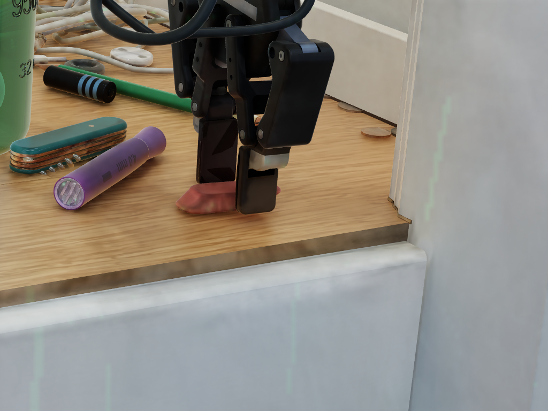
**Question:** To grasp the black striped cylinder @ (x=94, y=86), what opening width is needed, in cm?
**Answer:** 1.4

**Question:** Say which is more distant from the camera: the white cable @ (x=62, y=23) or the teal pocket knife @ (x=65, y=146).
**Answer:** white cable

**Question:** distance from the purple marker @ (x=120, y=165) to the teal pocket knife @ (x=65, y=146), in cm?
**Answer:** 4.5

